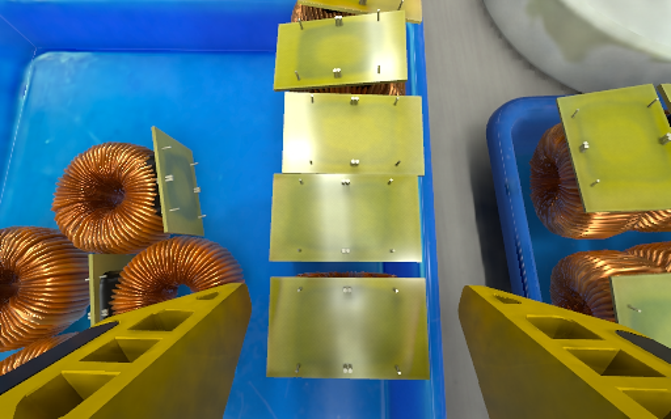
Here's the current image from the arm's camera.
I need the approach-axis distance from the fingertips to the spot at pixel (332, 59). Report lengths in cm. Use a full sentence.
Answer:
Only counting the approach direction, the spot at pixel (332, 59) is forward of the fingertip plane by 4.7 cm.
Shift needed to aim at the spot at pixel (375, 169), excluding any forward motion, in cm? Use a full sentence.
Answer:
The planar move that aligns the end effector with the spot at pixel (375, 169) is 0.7 cm right and 4.0 cm up.
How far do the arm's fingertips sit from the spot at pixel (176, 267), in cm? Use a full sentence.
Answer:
The spot at pixel (176, 267) sits 7.9 cm from the gripper's fingertips.
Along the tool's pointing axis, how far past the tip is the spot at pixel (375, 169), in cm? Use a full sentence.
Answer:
The forward offset of the spot at pixel (375, 169) from the gripper's fingertips along the tool axis is 2.1 cm.
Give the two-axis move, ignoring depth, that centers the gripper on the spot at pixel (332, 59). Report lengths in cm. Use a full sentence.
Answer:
Pointing the fingers straight at the spot at pixel (332, 59) calls for a shift of 0.9 cm left and 7.4 cm up.
